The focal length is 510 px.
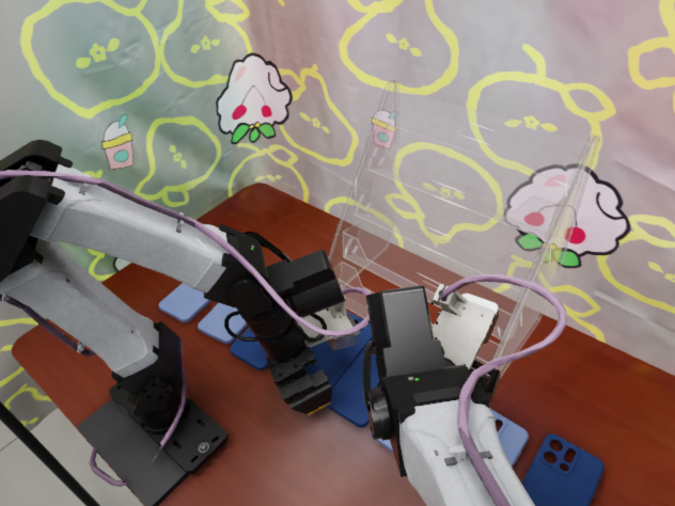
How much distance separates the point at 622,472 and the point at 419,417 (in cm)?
44.9

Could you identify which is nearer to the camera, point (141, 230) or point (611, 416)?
point (141, 230)

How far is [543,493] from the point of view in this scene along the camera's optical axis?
61.0 cm

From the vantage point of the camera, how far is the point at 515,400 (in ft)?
2.343

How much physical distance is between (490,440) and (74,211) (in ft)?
1.282

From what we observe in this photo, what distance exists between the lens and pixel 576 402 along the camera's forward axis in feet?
2.313

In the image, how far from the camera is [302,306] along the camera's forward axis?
0.616m

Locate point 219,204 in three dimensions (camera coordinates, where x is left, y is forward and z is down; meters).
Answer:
(0.260, 1.115, -0.107)

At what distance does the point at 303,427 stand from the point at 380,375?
11.74 inches

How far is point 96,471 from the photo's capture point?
2.173 ft

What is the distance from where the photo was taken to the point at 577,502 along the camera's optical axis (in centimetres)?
60.0

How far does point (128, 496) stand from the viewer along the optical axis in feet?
4.588

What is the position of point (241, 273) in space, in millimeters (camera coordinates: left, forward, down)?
(104, 549, 23)

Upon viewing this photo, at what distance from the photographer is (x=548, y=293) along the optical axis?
42.1cm

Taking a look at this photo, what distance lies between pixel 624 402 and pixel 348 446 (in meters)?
0.385

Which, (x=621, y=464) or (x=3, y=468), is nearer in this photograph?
(x=621, y=464)

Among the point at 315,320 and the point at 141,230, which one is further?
the point at 315,320

